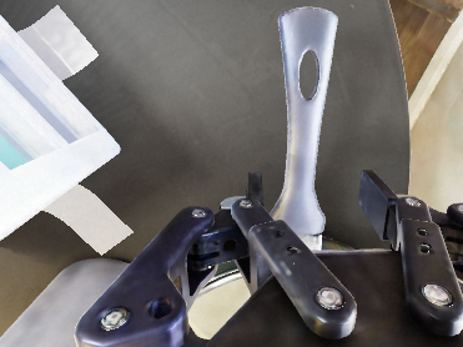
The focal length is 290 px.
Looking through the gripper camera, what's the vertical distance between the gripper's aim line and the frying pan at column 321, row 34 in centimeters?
8.1 centimetres up
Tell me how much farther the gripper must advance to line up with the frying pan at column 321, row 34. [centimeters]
2.2 centimetres
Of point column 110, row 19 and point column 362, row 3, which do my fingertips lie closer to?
Point column 362, row 3
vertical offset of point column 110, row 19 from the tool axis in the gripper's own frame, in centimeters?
9.9 centimetres up
